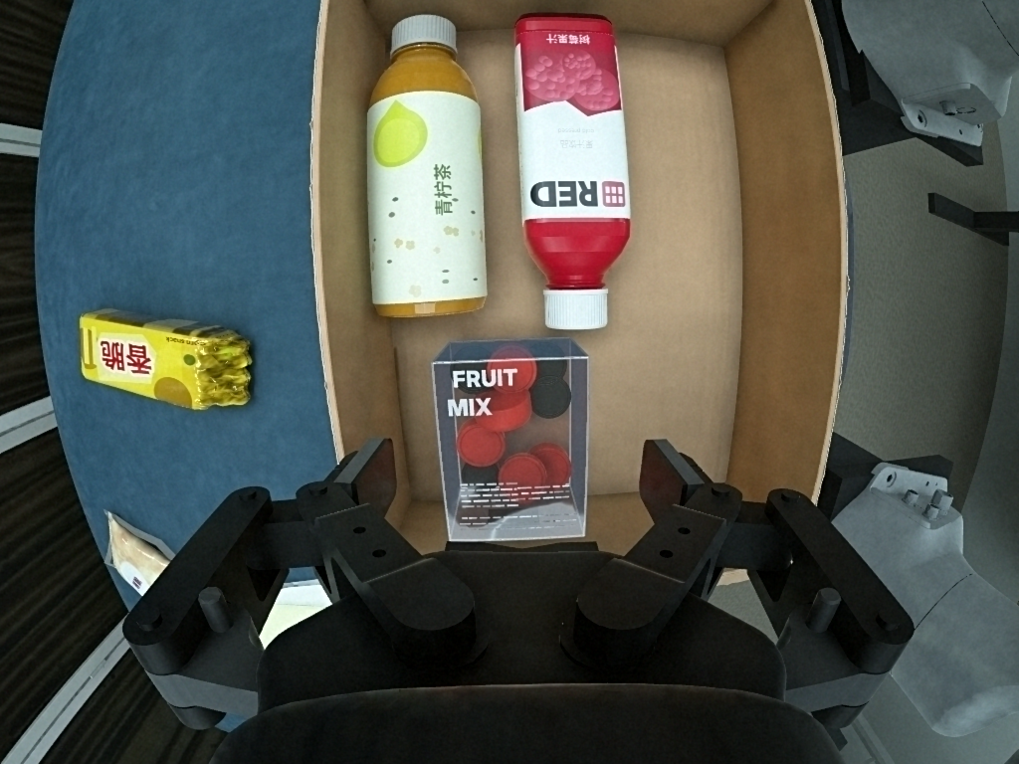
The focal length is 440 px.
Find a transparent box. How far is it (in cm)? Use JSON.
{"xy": [530, 491], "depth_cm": 24.1}
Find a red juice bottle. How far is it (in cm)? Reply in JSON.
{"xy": [581, 115], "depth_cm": 20.2}
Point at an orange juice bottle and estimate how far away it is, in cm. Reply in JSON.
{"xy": [414, 186], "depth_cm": 20.5}
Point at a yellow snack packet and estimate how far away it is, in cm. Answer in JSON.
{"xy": [211, 359], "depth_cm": 26.6}
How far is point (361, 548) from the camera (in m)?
0.071
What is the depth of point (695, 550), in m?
0.069
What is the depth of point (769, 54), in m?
0.187
